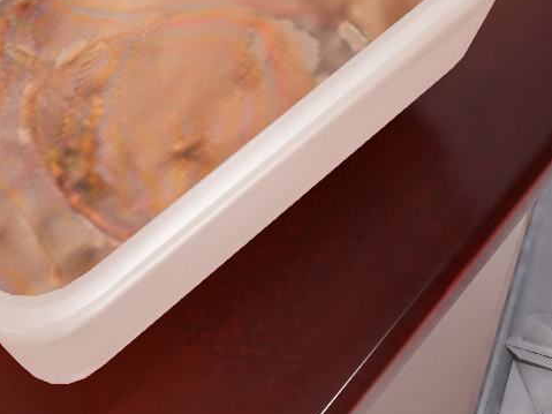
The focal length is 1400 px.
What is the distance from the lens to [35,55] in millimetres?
388

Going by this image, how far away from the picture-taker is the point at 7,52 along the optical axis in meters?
0.39

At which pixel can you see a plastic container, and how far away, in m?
(130, 305), 0.338 m

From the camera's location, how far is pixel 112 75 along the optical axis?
0.39 meters

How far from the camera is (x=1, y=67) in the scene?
1.263 ft

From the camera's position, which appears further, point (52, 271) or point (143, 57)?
point (143, 57)

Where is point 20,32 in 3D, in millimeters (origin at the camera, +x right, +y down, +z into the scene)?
(-71, -49, 391)

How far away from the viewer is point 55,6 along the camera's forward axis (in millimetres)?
397

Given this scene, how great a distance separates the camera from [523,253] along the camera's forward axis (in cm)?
95.2

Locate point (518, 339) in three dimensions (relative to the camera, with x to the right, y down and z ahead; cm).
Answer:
(15.9, 8.7, 92.3)

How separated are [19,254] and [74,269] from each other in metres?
0.01

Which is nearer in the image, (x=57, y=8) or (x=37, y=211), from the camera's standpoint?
(x=37, y=211)

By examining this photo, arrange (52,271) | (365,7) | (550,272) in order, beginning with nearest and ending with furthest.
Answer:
(52,271)
(365,7)
(550,272)

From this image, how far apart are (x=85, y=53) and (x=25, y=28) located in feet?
0.06

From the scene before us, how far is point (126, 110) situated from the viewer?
38.1 centimetres

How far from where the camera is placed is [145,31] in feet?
1.29

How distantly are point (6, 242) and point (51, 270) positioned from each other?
14 millimetres
